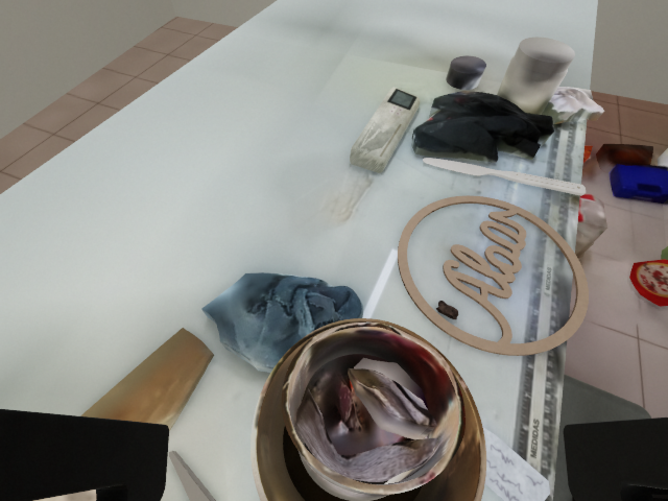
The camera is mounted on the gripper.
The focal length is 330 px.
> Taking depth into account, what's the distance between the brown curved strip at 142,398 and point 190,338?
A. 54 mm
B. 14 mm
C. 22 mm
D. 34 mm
A.
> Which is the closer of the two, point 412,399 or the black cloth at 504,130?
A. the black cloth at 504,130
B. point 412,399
B.
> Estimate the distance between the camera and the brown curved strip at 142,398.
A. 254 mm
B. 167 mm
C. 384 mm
A.
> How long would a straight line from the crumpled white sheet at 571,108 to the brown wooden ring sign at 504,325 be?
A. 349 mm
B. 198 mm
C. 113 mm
A.
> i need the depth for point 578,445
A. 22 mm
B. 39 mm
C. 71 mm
C.
